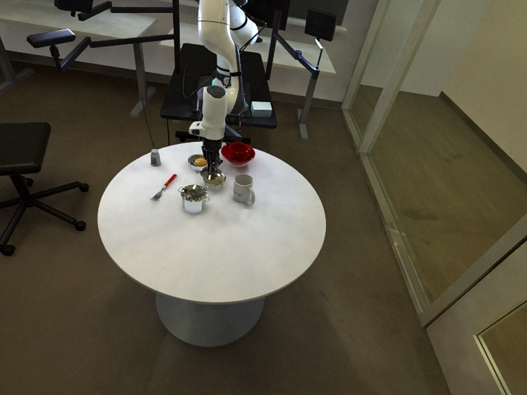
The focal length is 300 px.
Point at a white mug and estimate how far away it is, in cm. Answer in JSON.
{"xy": [243, 180], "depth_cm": 128.8}
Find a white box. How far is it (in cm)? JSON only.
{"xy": [263, 112], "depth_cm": 161.0}
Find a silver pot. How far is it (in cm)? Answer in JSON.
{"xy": [191, 206], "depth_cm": 116.5}
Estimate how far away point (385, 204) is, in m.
2.506
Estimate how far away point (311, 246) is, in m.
1.159
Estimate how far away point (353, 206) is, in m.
2.486
